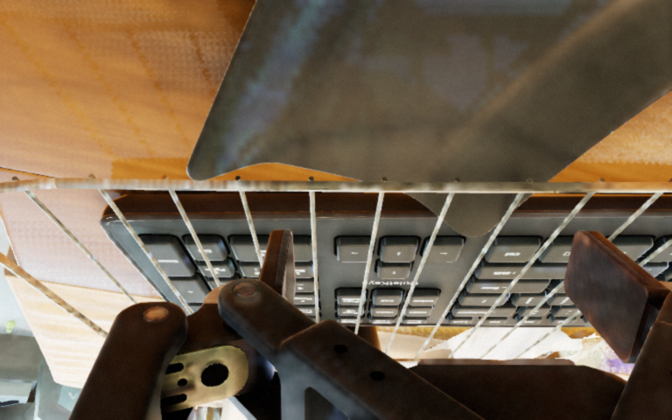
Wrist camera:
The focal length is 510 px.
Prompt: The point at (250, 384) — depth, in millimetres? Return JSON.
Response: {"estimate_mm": 113}

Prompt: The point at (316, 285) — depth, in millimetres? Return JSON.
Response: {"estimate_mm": 210}

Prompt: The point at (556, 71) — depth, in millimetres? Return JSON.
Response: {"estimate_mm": 131}

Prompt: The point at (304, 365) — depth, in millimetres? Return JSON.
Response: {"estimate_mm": 87}

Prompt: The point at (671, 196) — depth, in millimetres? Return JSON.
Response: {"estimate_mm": 202}

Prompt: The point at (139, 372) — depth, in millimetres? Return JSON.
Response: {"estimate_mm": 88}

